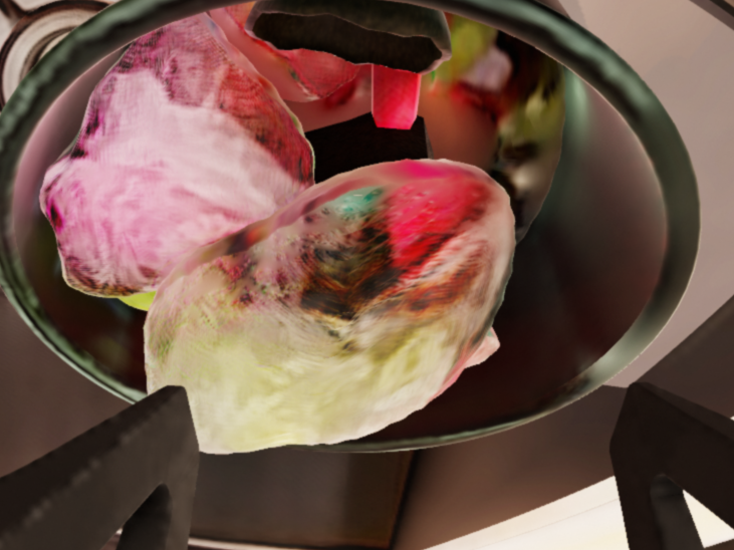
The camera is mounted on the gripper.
Query: I'm wondering how far pixel [686, 447] is from pixel [726, 4]. (in cm) Reply in plain English.
Result: A string stretched from pixel [726, 4] to pixel [686, 447] would measure 7.5 centimetres.
Query: Distance, pixel [181, 312] to pixel [81, 88], in cm? Reply in plain English.
Result: A straight line from pixel [181, 312] to pixel [81, 88] would be 9.2 centimetres long.
Query: How far from the camera would you say pixel [181, 312] is, in cm? Reply in plain English.
Result: The range from the camera to pixel [181, 312] is 15.7 centimetres.
Query: Of pixel [81, 88] and pixel [526, 419], which lies nearer to the camera? Reply in plain English.
Result: Looking at pixel [81, 88] and pixel [526, 419], what sits nearer the lens is pixel [81, 88].
Query: Who's closer to the camera, pixel [653, 242] or pixel [726, 4]? Reply in plain English.
Result: The nearer to the camera, of pixel [653, 242] and pixel [726, 4], is pixel [726, 4].
Query: Determine the distance from pixel [526, 419] to pixel [623, 70]. (in cm) Reply in plain English.
Result: Pixel [623, 70] lies at a distance from pixel [526, 419] of about 17.3 centimetres.
Query: What is the distance between the camera and pixel [623, 70], in cm? Reply in plain English.
Result: Pixel [623, 70] has a depth from the camera of 10.5 centimetres.
Query: Compute the depth of pixel [686, 447] in camera coordinates. (in cm) Reply in plain English.
Result: Pixel [686, 447] is at a depth of 6.1 centimetres.
